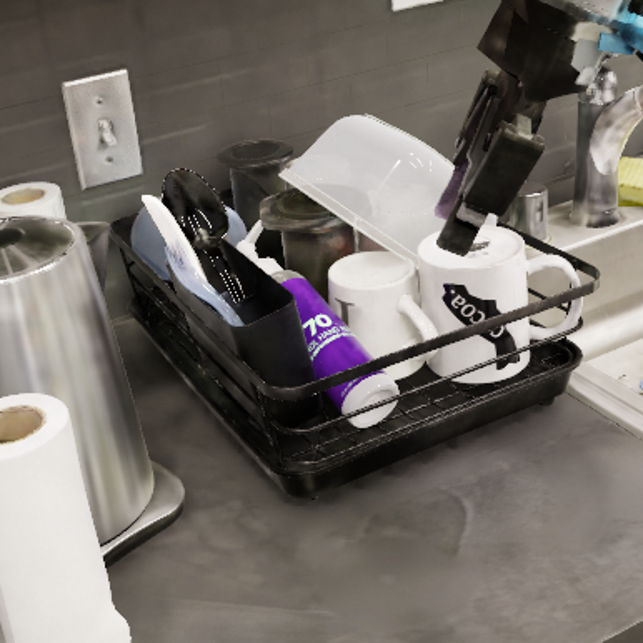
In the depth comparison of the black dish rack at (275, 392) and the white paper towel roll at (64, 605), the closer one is the white paper towel roll.
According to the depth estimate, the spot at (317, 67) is 44 inches from the camera.
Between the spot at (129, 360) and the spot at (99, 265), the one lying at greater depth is the spot at (129, 360).
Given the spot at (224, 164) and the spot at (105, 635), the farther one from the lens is the spot at (224, 164).
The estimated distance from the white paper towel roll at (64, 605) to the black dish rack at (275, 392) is 8 inches.
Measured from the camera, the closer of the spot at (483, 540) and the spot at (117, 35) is the spot at (483, 540).
